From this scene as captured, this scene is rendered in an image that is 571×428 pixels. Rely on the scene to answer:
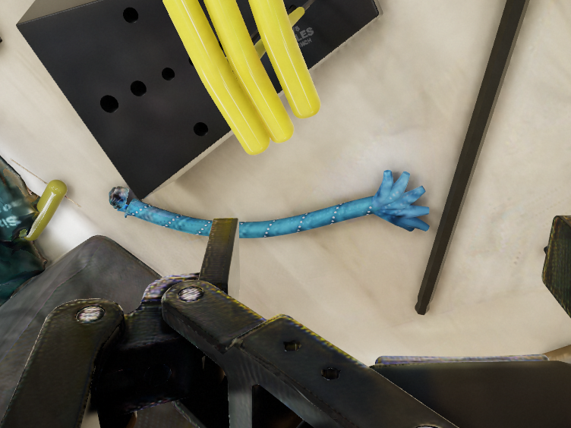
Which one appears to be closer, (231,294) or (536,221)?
(231,294)

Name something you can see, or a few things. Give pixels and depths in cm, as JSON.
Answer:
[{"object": "yellow hex key", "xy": [191, 16], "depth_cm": 23.5}]

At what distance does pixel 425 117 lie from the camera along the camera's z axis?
1.199ft

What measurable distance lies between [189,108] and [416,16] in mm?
146

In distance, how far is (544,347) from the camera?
44.7 cm

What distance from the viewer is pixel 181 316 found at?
108 millimetres

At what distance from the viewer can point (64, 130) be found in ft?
1.433

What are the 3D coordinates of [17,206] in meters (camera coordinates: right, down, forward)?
(-0.215, -0.006, 0.463)

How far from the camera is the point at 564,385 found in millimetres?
92

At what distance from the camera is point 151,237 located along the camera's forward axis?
47.7cm

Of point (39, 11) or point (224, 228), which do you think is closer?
point (224, 228)

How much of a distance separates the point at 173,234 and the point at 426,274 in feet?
0.661

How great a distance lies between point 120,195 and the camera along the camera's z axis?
1.452 ft

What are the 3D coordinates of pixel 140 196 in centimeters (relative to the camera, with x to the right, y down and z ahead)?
(-9.8, -1.2, 39.1)

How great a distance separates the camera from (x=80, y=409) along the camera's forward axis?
0.086 metres

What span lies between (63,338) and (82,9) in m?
0.282

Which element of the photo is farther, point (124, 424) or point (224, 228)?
point (224, 228)

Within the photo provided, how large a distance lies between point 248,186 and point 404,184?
4.51 inches
